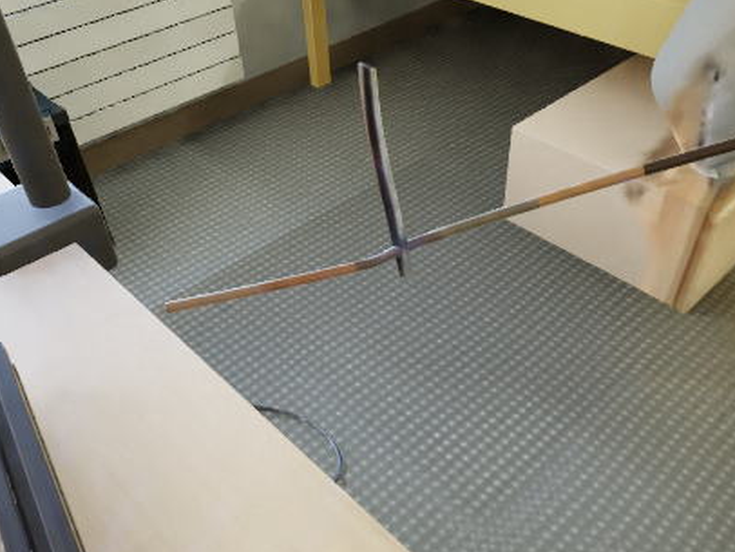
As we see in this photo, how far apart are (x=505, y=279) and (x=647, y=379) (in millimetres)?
404

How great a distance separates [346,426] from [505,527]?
36.2 cm

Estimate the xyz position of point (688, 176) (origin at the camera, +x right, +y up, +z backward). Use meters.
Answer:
(0.682, 0.209, -1.534)

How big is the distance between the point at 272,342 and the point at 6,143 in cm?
115.1

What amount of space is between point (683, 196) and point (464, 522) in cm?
80.2

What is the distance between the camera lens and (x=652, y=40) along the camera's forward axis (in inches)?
60.25

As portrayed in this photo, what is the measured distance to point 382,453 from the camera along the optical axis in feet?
4.423

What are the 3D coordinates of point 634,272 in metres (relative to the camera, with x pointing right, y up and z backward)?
(0.615, 0.006, -1.651)

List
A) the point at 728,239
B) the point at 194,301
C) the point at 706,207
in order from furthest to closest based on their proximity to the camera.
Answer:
the point at 728,239 → the point at 706,207 → the point at 194,301

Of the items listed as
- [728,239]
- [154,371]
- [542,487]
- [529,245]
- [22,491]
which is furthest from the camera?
[529,245]

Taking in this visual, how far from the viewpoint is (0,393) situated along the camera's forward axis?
33.8 cm

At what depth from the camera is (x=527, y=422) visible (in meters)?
1.389

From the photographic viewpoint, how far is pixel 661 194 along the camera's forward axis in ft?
4.931

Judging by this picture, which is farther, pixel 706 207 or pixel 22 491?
pixel 706 207

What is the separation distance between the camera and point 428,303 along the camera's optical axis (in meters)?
1.661

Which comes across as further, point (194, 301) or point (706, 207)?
point (706, 207)

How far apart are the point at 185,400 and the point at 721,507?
1166 millimetres

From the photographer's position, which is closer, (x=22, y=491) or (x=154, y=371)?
(x=22, y=491)

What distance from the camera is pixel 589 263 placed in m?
1.745

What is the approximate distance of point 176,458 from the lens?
34.7cm

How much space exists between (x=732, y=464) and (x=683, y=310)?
15.85 inches

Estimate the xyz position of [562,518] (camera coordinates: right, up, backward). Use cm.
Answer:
(34.0, -42.4, -122.9)

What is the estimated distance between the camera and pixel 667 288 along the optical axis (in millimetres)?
1603
